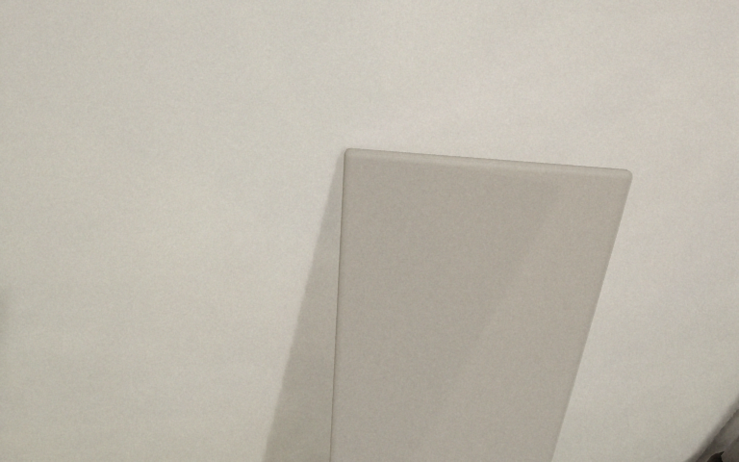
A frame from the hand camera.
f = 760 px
Weighing the spot at pixel (x=730, y=449) against the light grey rectangular panel at (x=483, y=253) for camera distance, the nearer is the light grey rectangular panel at (x=483, y=253).
In camera coordinates, the spot at pixel (x=722, y=458) has a depth of 23.4cm.
Measured point to point, the spot at pixel (x=737, y=447) and the light grey rectangular panel at (x=483, y=253) are 16.0cm apart.
